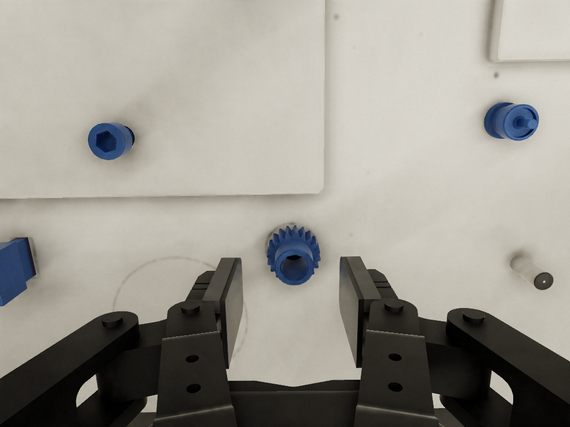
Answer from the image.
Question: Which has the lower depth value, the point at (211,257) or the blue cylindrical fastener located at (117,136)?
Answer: blue cylindrical fastener located at (117,136)

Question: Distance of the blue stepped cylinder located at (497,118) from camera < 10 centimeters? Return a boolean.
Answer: False

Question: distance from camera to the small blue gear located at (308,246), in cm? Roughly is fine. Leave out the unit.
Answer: 17

